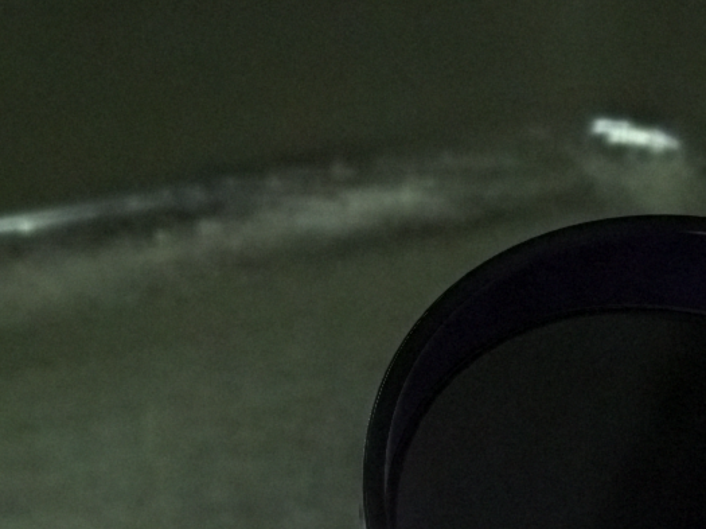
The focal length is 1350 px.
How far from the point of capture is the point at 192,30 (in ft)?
1.141

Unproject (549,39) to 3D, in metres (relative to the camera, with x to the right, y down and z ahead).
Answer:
(0.055, -0.063, 0.385)

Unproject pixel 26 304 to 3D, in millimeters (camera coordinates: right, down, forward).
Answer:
(-92, 11, 376)

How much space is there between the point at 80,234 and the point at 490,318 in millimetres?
213

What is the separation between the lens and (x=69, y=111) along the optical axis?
356 mm

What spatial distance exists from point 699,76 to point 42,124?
183mm

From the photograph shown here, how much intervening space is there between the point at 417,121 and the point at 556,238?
21.0 centimetres

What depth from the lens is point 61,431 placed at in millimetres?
352

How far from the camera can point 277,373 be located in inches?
14.49

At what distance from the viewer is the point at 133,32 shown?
343 millimetres

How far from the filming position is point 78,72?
34.7 centimetres

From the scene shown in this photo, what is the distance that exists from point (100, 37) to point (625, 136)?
0.530ft

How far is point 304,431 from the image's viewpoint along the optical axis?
357mm

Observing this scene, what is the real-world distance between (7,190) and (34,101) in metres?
0.032

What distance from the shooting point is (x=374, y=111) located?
1.270 ft

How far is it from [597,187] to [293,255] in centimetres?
9.4

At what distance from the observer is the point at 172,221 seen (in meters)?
0.386

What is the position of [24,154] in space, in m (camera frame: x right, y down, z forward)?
(-0.089, -0.030, 0.363)
